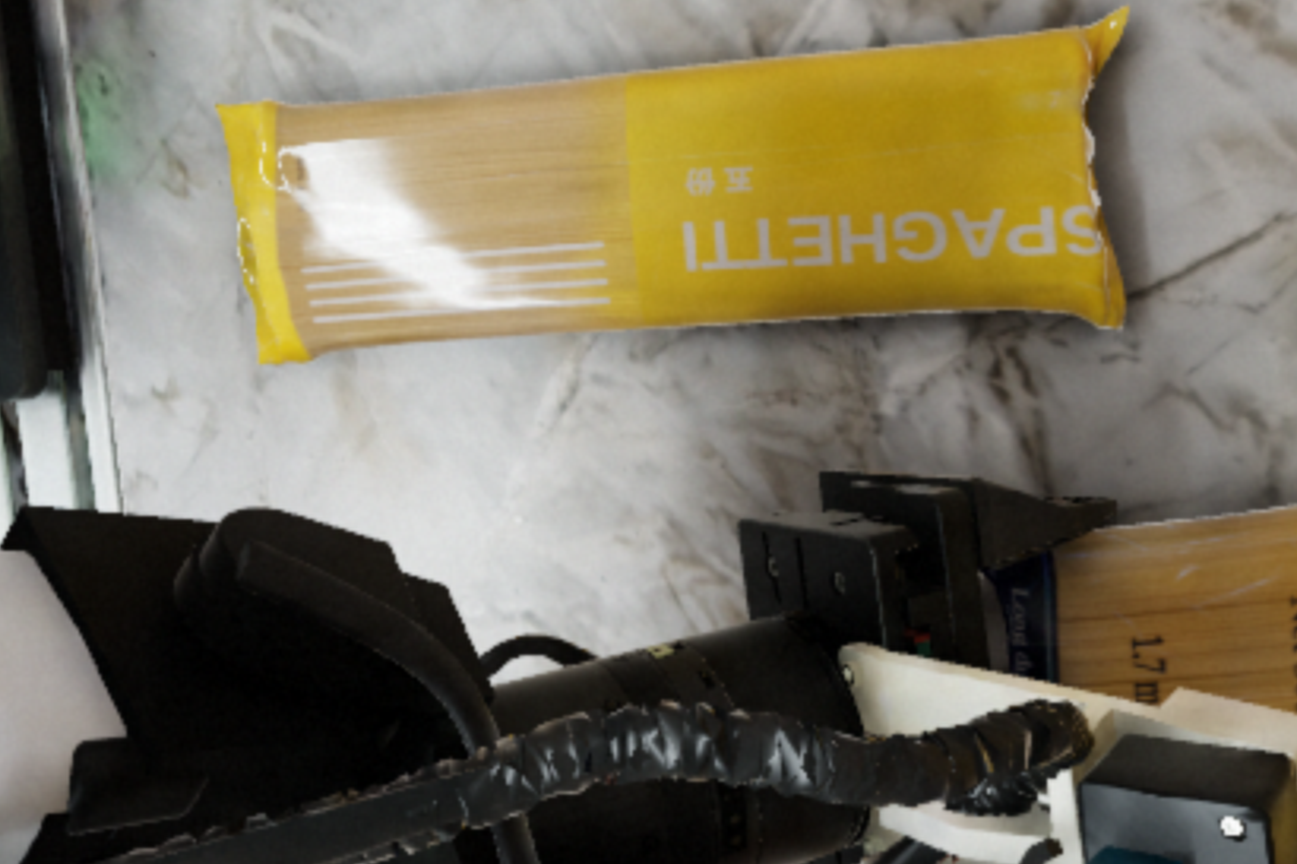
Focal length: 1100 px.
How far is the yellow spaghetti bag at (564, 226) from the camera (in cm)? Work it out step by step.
Actual span ≈ 26.1 cm
Edges: (240, 261), (1094, 170)
Span in pixels = √((1094 − 240)² + (261 − 170)²) = 859 px
Depth = focal length × actual span ÷ span in pixels = 1100 × 26.1 ÷ 859 = 33.4 cm
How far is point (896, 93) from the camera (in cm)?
31.0
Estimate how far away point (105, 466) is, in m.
0.410
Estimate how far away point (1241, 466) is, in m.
0.317
